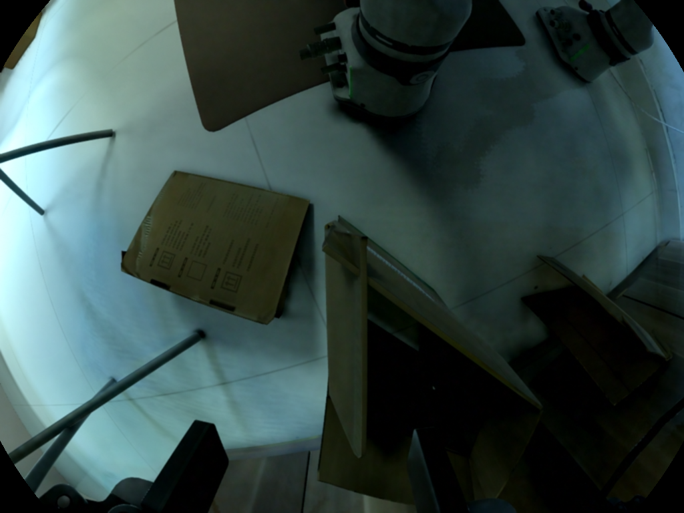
In the photo, does the brown printed cardboard box at (200, 254) appear to the left of the hand? Yep.
Say which of the large brown cardboard box at (494, 399) and the point at (157, 214) is closer to the gripper's fingertips. That's the large brown cardboard box at (494, 399).
wrist cam says up or down from the gripper axis for the brown printed cardboard box at (200, 254)? Up from the camera's view.
Should the jaws be shifted right to match up with the point at (401, 495)? Yep.
How far away along the pointing direction is the brown printed cardboard box at (200, 254) from the gripper fingertips (cm)? 29.0 cm in the pointing direction.
Looking at this photo, what's the depth of the point at (401, 495) (cm)? It's 16.2 cm away.
Under 17 cm from my fingertips to the point at (282, 313)? Nope.
